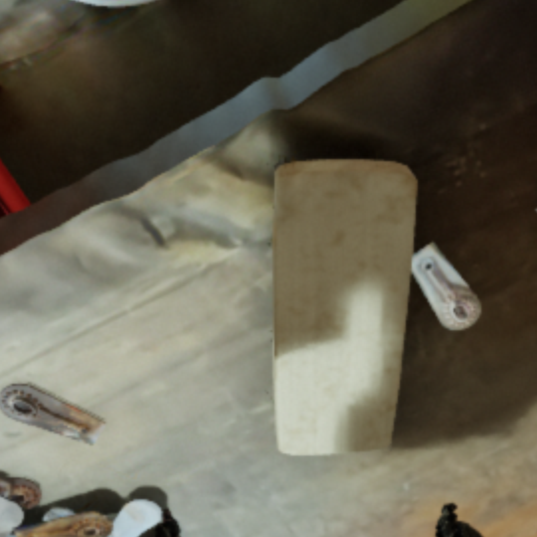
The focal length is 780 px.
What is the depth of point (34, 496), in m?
0.225
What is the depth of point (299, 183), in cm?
16.1
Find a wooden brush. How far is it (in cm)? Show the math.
Pixel: (353, 321)
Endpoints: (272, 303), (407, 312)
Size in the image = √((407 − 272)² + (312 − 303)²) = 135 px
Actual size ≈ 3.1 cm
Depth = focal length × actual size ÷ size in the image = 780 × 3.1 ÷ 135 = 17.9 cm
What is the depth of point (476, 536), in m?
0.132
